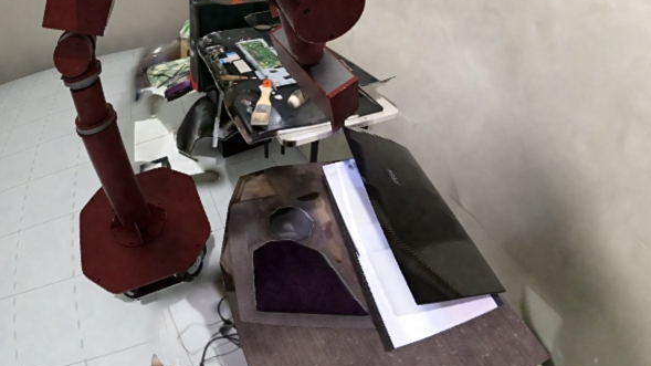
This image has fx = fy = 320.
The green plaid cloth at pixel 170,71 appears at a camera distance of 132.1 centimeters.
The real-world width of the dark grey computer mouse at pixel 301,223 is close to 10.1 centimeters.
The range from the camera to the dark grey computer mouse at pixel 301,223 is 66.7 centimeters.
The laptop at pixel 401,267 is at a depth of 45.5 centimeters.
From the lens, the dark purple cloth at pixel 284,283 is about 53.7 centimeters away.
